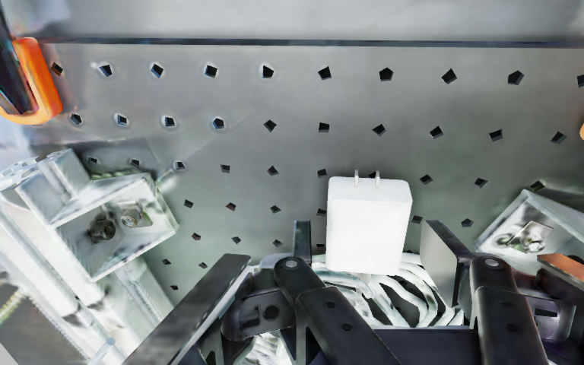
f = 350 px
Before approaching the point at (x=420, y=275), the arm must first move 38 mm right and 36 mm down.
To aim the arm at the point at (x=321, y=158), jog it 20 mm left and 33 mm up.
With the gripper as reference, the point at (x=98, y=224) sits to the left.
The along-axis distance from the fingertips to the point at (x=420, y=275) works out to 23 mm.
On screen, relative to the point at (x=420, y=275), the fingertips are higher.
